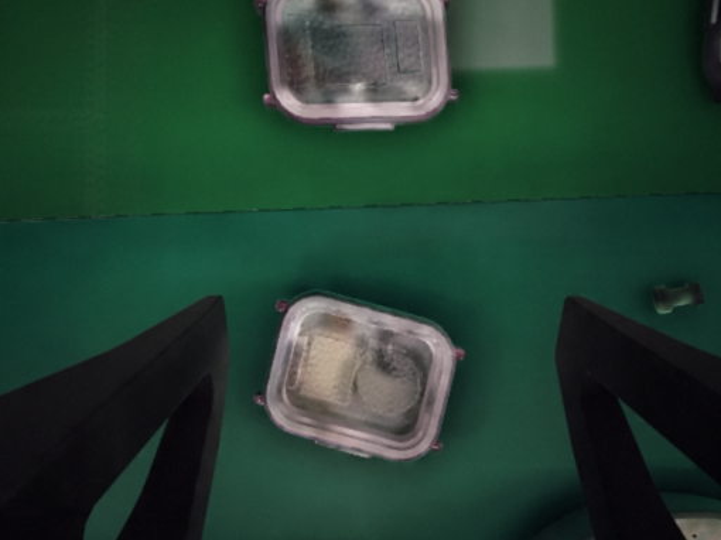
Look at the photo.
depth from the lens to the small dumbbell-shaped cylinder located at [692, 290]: 18.3 cm
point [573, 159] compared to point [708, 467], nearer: Point [708, 467]
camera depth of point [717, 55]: 17.7 cm
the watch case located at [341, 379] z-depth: 18.0 cm
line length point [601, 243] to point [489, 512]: 7.8 cm
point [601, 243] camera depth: 18.6 cm
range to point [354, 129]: 17.8 cm
